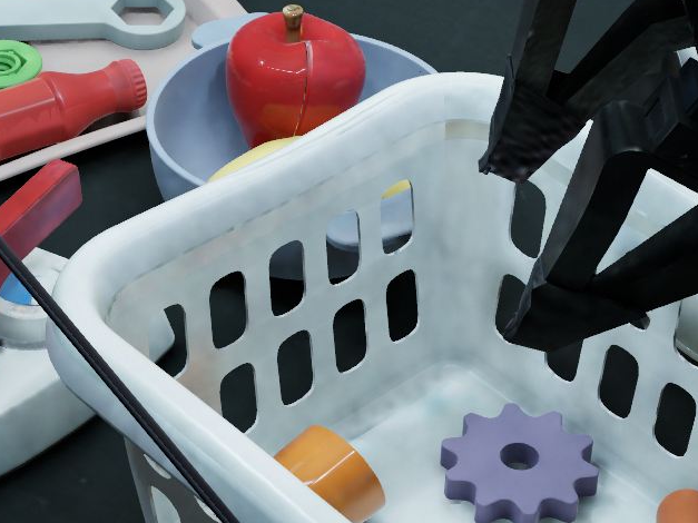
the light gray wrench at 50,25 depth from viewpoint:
0.97 metres
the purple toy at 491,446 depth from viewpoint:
0.77 metres
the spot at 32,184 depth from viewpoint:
0.78 metres
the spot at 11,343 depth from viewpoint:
0.79 metres
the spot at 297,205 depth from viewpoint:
0.73 metres
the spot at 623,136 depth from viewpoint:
0.51 metres
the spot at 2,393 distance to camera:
0.77 metres
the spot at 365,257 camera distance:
0.77 metres
